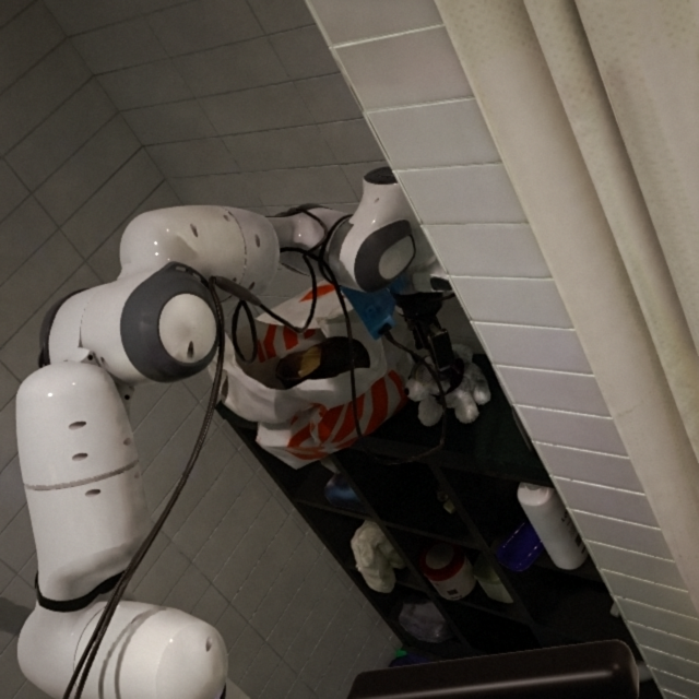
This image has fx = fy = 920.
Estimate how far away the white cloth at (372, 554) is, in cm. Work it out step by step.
Real span ≈ 14.5 cm
Edge pixels: (356, 531), (394, 585)
Span in pixels = sqrt((394 - 356)^2 + (585 - 531)^2) = 66 px
Depth = focal length * real span / span in pixels = 920 * 14.5 / 66 = 202.1 cm
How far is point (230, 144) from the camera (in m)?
1.521
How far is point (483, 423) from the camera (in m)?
1.450
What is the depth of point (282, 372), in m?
1.688
